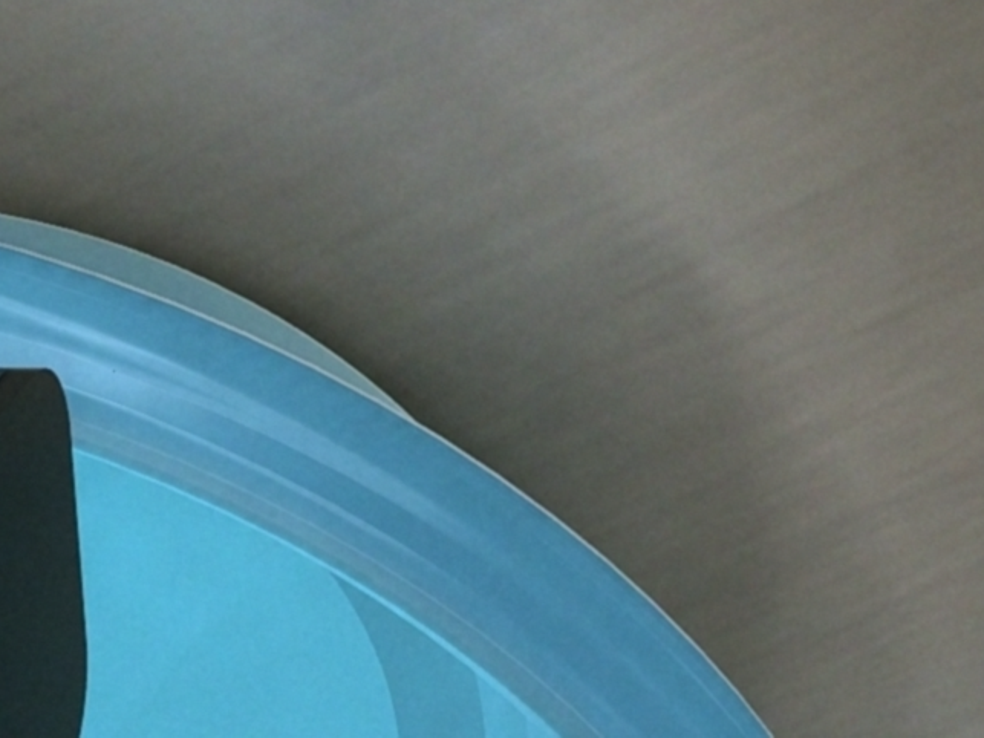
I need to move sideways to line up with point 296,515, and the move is 1.9 centimetres to the left.
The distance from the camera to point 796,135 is 21.0 centimetres.
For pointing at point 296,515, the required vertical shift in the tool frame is down.
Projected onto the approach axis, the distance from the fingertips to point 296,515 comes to 4.4 centimetres.
